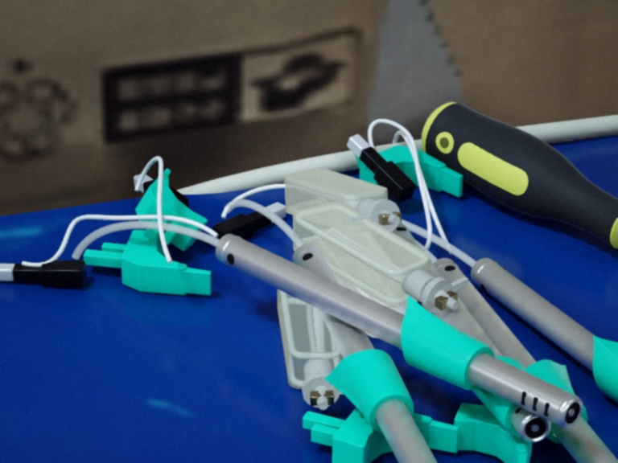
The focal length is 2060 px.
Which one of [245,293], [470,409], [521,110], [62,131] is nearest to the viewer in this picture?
[470,409]

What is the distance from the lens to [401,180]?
65.7 cm

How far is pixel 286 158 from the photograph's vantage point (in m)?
0.69

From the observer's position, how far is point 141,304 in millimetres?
614

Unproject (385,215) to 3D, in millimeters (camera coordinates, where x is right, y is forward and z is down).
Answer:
(23, 608, -5)

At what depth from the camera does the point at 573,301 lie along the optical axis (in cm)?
61.7

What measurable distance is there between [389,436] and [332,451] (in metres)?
0.02

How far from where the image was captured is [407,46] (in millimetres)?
682

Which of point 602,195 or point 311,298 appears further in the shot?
point 602,195

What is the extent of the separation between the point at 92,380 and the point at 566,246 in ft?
0.53

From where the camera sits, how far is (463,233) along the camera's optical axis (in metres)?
0.65

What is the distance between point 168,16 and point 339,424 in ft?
0.54

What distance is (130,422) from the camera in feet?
1.84

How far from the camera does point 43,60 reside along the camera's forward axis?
0.65 meters

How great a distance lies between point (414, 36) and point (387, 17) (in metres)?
0.01

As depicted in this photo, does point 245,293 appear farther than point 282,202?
No

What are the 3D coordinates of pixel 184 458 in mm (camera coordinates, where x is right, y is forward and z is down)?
(-33, 548, 61)
